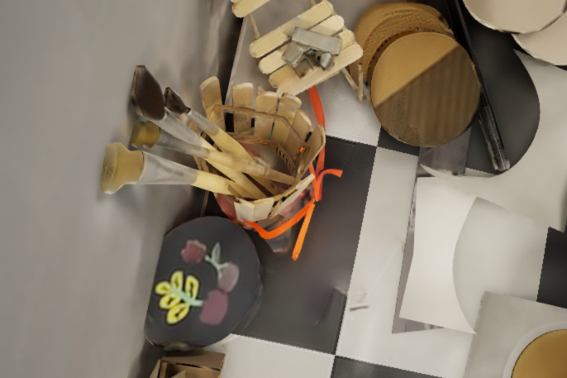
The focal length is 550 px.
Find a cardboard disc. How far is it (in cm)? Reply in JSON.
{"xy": [417, 83], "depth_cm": 36.5}
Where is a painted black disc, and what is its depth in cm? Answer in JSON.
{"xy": [182, 299], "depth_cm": 32.2}
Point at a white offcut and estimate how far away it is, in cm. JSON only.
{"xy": [548, 179], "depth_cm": 38.6}
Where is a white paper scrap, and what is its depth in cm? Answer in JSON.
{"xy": [445, 207], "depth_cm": 37.3}
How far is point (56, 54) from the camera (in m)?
0.126
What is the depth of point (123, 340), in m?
0.263
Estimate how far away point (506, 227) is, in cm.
38.1
